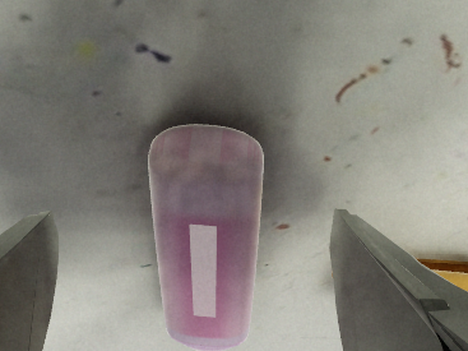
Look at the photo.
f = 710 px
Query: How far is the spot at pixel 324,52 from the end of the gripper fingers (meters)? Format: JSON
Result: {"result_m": 0.041}
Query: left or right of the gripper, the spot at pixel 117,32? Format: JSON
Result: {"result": "left"}
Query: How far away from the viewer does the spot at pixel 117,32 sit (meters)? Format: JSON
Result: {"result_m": 0.122}
